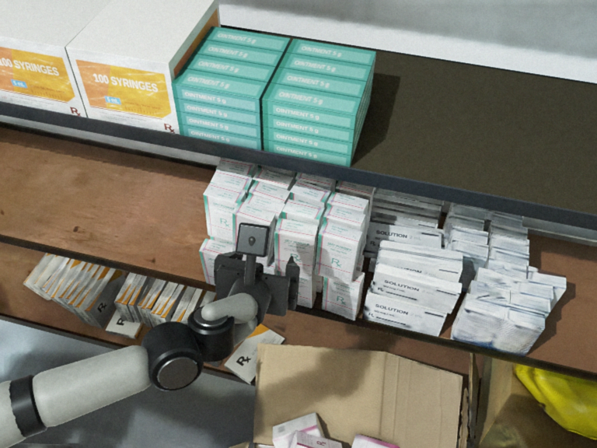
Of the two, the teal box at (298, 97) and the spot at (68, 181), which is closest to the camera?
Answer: the teal box at (298, 97)
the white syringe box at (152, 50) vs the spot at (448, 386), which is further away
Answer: the spot at (448, 386)
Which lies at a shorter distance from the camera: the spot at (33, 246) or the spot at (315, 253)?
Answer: the spot at (315, 253)
